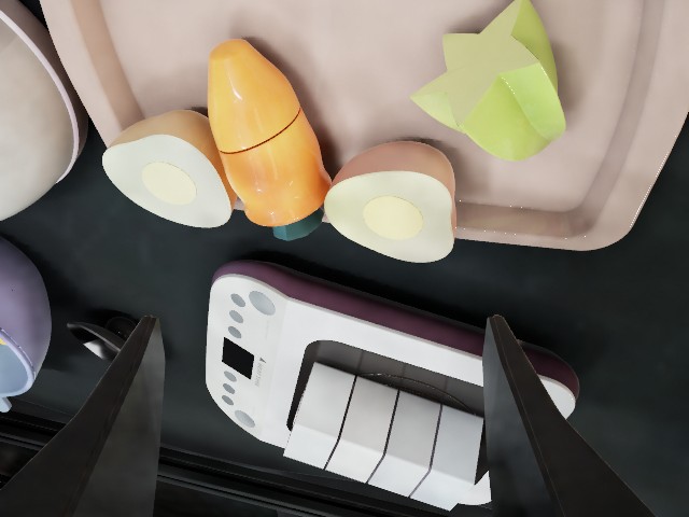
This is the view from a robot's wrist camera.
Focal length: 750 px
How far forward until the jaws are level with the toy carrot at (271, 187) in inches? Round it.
5 in

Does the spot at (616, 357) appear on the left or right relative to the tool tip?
Right

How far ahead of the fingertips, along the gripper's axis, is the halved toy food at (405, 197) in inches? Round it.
5 in

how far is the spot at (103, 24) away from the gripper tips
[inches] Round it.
7 in

